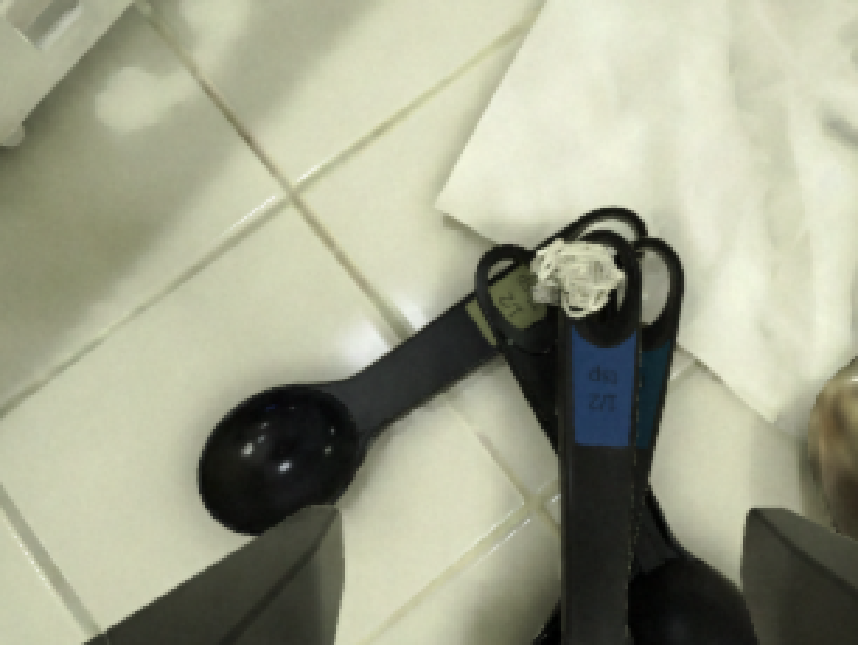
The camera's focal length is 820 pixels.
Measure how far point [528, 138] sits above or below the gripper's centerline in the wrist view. Up: 4.1 cm
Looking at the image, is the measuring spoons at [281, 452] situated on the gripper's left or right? Left
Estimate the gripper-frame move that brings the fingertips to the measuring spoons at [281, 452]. Left: 6.2 cm, down: 4.0 cm, forward: 11.5 cm
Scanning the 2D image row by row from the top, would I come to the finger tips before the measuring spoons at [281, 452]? No
